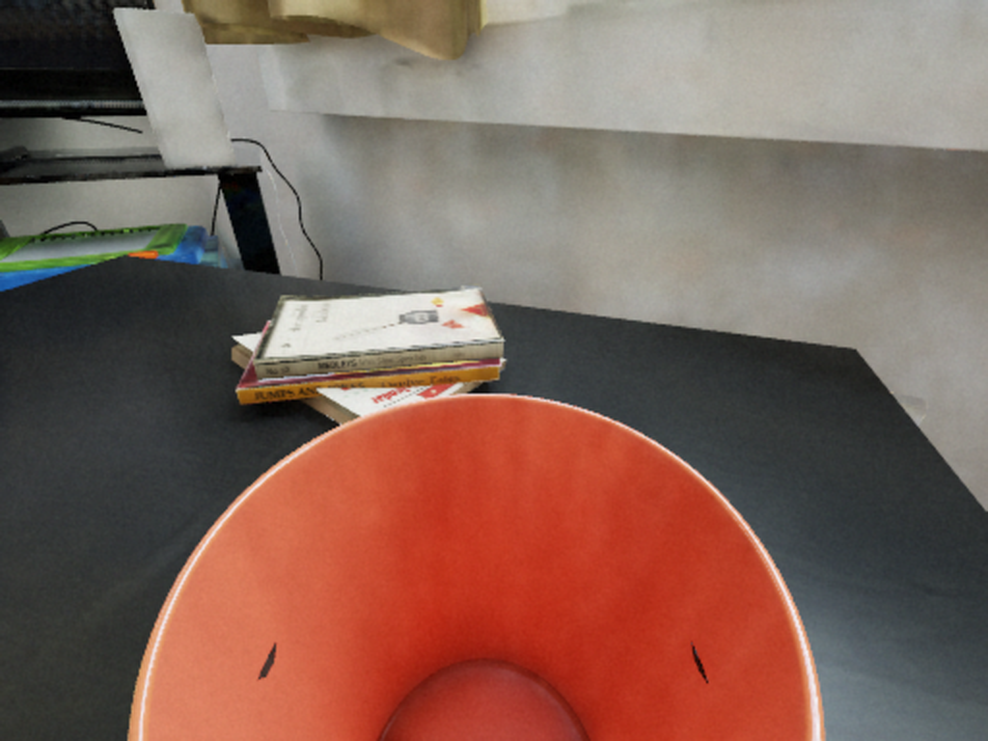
Input: how far left or right do the fingers have to go to be in line with the cream book at x=429, y=317
Measure in centimeters.
Output: left by 5.2 cm
Input: How far in front of the tool tip does the cream book at x=429, y=317 sit along the tool axis, ignoring sideways offset? Measure in centimeters.
Output: 29.2 cm
